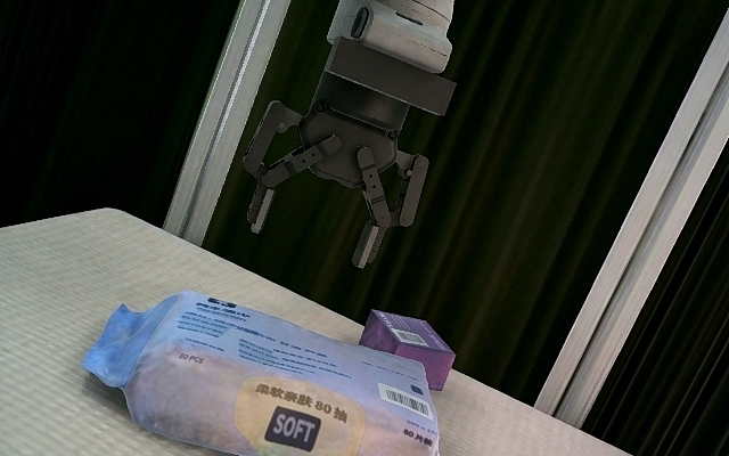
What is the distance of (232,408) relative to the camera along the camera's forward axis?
1.601 feet

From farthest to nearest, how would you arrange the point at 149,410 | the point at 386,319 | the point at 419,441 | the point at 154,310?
the point at 386,319 > the point at 154,310 > the point at 419,441 > the point at 149,410

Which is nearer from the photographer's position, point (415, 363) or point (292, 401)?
point (292, 401)

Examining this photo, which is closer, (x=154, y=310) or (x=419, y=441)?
(x=419, y=441)

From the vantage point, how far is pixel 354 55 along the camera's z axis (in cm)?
53.8

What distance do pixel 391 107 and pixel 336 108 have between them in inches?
1.65

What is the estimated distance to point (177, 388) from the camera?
483 mm

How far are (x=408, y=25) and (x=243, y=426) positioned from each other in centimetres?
29.1

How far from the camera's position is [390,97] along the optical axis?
59.2 centimetres

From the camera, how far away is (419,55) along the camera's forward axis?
53.8 centimetres

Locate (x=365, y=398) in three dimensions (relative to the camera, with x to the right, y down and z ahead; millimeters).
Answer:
(0, 115, 523)

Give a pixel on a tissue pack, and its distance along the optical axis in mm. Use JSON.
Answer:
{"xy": [336, 395], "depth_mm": 513}

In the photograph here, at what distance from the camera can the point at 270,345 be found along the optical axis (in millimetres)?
543

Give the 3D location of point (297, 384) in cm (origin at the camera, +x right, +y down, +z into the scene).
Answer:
(-4.4, 10.3, 50.8)

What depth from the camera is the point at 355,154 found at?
0.617 m

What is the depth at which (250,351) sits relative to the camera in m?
0.524

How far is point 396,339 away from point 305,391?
0.204m

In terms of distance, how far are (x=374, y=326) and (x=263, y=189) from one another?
0.634ft
